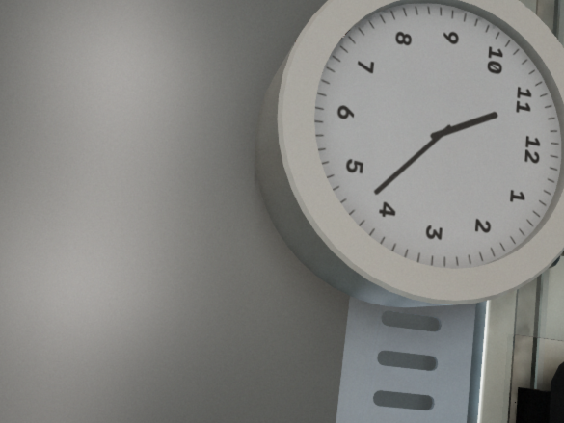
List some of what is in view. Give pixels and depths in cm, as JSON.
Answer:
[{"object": "white round clock", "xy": [394, 158], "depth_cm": 16.6}]

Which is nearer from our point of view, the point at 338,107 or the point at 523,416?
the point at 338,107

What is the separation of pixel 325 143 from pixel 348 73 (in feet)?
0.060

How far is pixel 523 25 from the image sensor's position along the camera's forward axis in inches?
6.89

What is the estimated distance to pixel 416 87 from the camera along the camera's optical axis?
0.170m

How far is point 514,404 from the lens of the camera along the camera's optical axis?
0.657 ft

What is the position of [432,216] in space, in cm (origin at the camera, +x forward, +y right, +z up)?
(16.5, 3.6, -0.1)

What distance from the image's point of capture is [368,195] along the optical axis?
0.534ft

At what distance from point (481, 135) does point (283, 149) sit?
5.2 cm

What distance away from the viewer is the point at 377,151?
0.541ft

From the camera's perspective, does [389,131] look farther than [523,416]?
No

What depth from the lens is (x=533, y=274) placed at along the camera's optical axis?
6.49 inches

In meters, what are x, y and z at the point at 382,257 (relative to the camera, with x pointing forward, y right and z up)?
(0.157, 0.023, -0.011)

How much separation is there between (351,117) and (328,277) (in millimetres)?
42

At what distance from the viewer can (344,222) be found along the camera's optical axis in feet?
0.514

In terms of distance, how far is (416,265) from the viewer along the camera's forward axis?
0.159 metres
